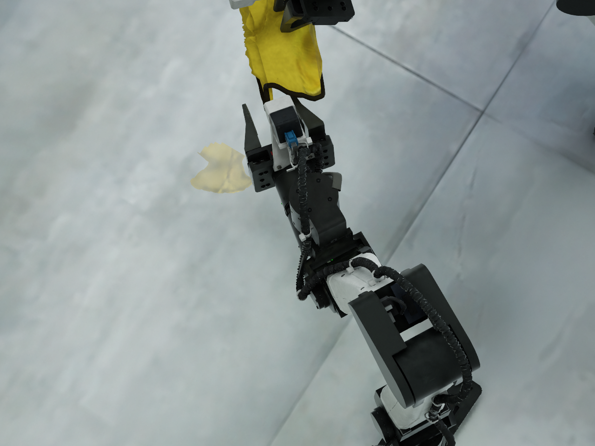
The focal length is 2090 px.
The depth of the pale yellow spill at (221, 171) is 2.70 m.
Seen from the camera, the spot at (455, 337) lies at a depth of 2.14 m.
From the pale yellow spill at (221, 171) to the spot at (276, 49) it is 0.27 m.
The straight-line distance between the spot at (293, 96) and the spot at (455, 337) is 0.47 m.
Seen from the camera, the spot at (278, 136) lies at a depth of 2.40 m.
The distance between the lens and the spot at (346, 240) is 2.41 m.
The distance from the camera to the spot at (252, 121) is 2.49 m.
